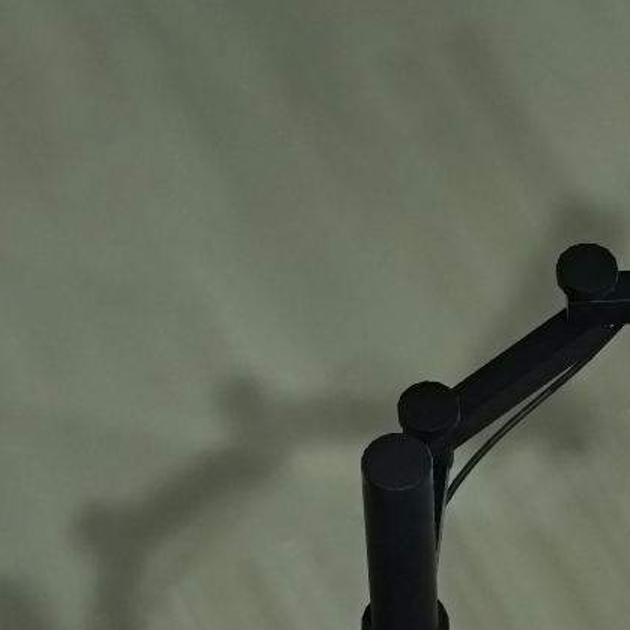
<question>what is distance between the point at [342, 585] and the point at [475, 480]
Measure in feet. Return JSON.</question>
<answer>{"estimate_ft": 0.6}</answer>
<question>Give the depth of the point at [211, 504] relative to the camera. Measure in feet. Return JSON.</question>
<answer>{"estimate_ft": 9.5}</answer>
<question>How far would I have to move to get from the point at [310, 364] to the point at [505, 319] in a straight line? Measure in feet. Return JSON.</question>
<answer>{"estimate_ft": 0.7}</answer>
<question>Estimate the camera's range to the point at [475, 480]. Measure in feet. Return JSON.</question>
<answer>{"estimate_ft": 9.5}</answer>
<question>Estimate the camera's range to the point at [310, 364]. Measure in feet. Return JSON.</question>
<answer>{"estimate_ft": 9.8}</answer>
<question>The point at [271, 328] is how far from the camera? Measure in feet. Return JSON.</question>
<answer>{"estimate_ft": 9.9}</answer>
